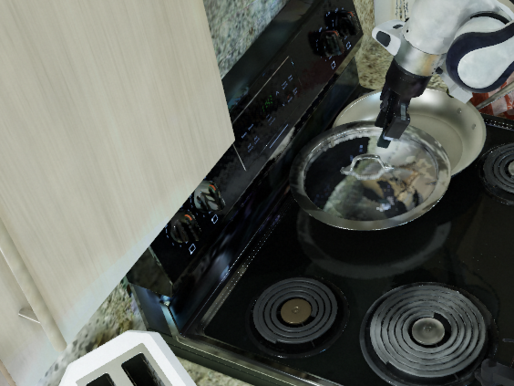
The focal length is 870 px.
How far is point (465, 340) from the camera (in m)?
1.449
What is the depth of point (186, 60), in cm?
93.7
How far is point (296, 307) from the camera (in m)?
1.535
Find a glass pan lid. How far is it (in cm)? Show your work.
Location: (323, 186)
Opposite edges: (288, 175), (450, 175)
Apparent span = 450 - 288 = 162 px
Real span ≈ 31.4 cm
Depth = focal length · real span / apparent span = 870 · 31.4 / 162 = 168.6 cm
